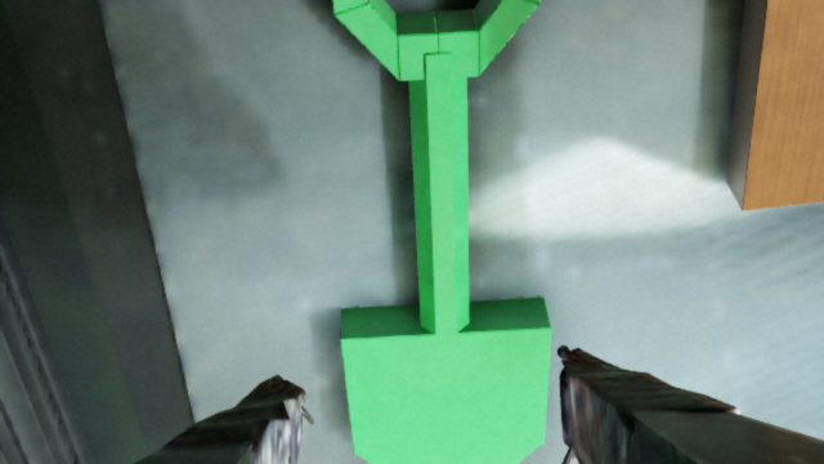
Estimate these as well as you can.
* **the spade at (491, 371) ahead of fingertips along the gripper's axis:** 7 centimetres.
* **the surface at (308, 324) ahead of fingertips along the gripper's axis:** 8 centimetres.
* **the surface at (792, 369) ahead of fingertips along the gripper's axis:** 9 centimetres.
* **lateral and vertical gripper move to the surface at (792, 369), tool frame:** Right: 11 centimetres, down: 6 centimetres.
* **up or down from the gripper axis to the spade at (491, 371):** Down.
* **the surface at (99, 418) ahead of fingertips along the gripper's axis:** 9 centimetres.
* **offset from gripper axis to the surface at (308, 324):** Left: 3 centimetres, down: 4 centimetres.
